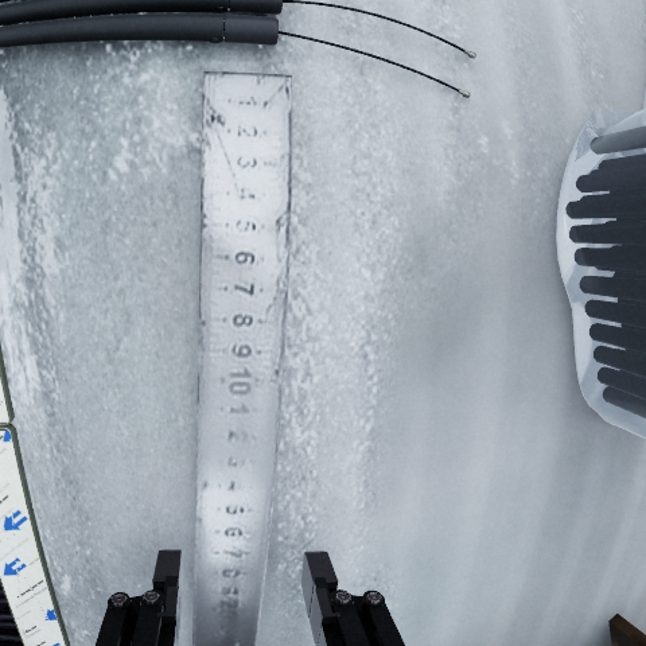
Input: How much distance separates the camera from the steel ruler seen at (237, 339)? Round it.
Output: 16 cm.
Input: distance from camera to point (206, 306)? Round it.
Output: 16 cm.
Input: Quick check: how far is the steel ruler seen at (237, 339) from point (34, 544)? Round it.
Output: 11 cm.
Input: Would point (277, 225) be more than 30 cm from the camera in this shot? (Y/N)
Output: N.
